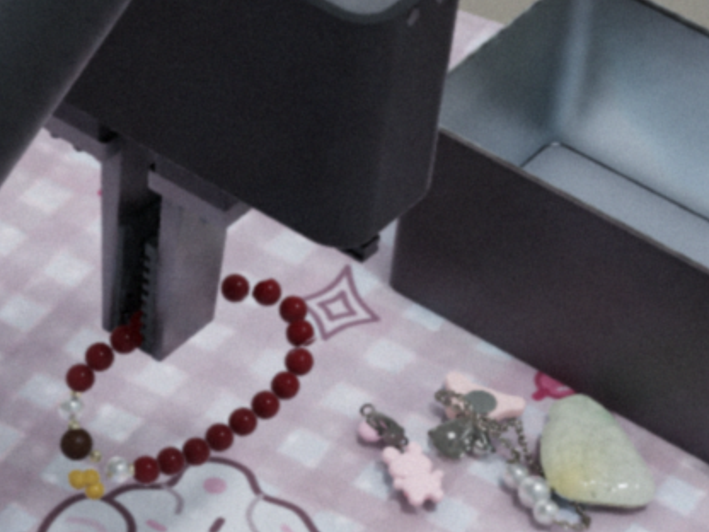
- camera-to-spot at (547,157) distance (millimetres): 1261
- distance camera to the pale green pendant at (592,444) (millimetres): 1152
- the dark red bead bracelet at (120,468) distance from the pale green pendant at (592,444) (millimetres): 155
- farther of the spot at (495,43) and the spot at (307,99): spot at (495,43)
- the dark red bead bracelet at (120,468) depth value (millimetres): 1069
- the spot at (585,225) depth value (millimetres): 1142
